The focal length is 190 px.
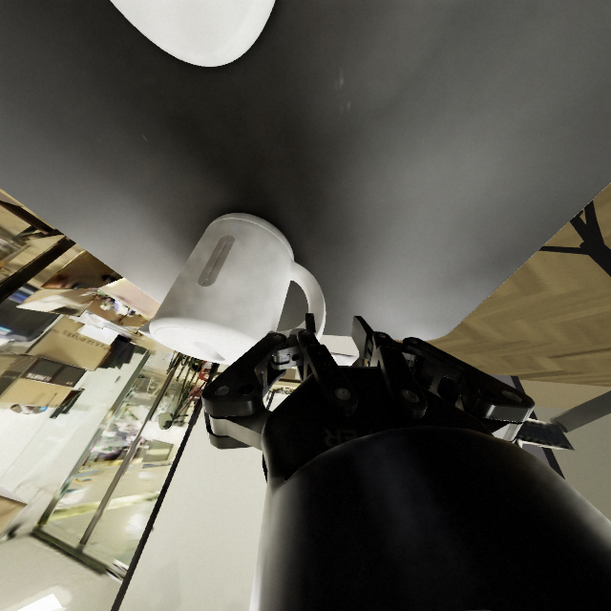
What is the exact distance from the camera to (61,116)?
0.180 meters

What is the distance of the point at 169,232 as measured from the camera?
0.922ft

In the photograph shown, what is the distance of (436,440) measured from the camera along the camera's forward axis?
0.113 feet

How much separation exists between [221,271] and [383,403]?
0.171 meters

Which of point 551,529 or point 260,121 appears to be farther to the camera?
point 260,121

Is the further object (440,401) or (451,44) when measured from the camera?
(451,44)

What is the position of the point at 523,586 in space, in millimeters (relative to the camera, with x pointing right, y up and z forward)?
(23, -30, 20)

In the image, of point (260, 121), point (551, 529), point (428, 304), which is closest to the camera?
point (551, 529)

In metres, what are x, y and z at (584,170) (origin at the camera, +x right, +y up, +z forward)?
(0.237, 0.115, 0.157)

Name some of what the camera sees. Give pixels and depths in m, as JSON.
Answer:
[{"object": "white electric kettle", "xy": [258, 257], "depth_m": 0.205}]

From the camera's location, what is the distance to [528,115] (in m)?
0.137

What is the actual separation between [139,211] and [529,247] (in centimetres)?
50.0

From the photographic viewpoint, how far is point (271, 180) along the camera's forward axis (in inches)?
7.88

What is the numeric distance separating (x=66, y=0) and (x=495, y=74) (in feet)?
0.964

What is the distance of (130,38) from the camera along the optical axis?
135 millimetres

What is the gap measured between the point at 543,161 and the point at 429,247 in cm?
10.4

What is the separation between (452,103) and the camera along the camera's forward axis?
0.452 ft

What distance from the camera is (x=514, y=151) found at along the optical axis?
0.505ft
